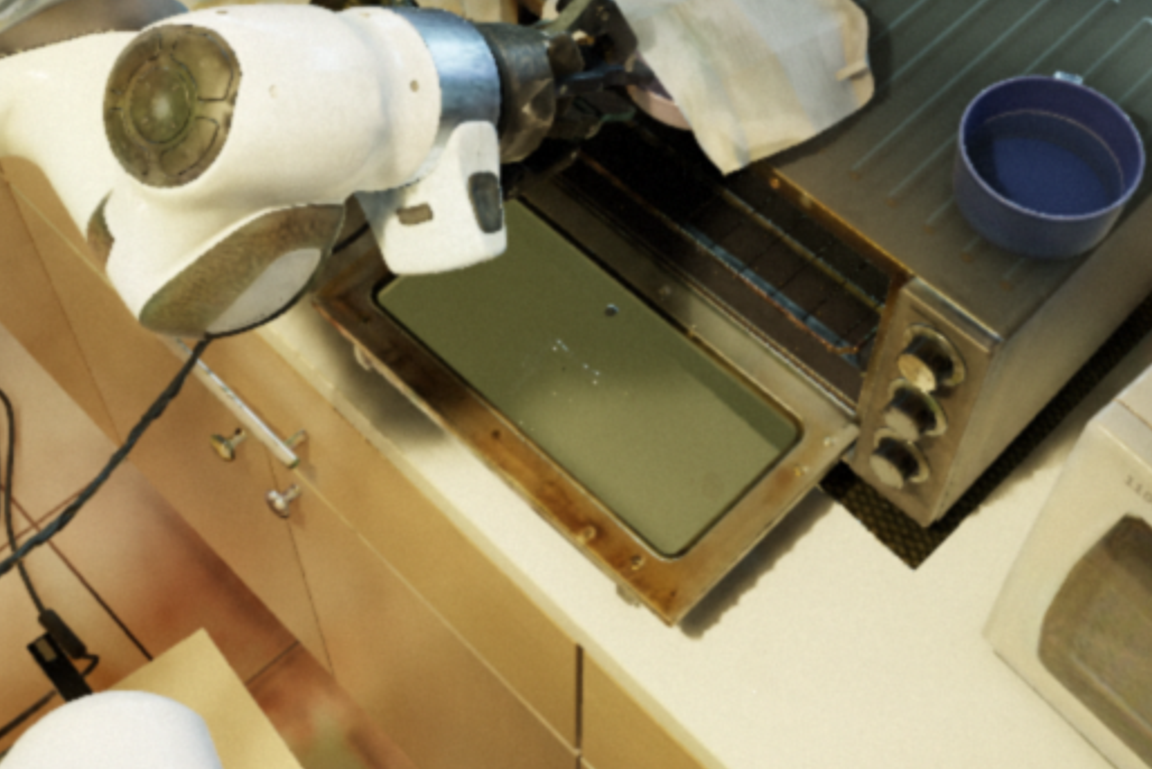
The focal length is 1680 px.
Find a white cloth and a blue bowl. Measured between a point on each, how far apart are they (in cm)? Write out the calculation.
White cloth: at (727, 59), depth ≈ 98.9 cm
Blue bowl: at (1020, 158), depth ≈ 100.9 cm
Offset across the image ≈ 18.6 cm
Depth offset = 100.9 − 98.9 = 2.0 cm
Distance = √(offset across the image² + depth offset²) = √(18.6² + 2.0²) = 18.7 cm
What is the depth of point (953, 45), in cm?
109.1
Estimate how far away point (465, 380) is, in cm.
114.8
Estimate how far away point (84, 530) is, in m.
2.152
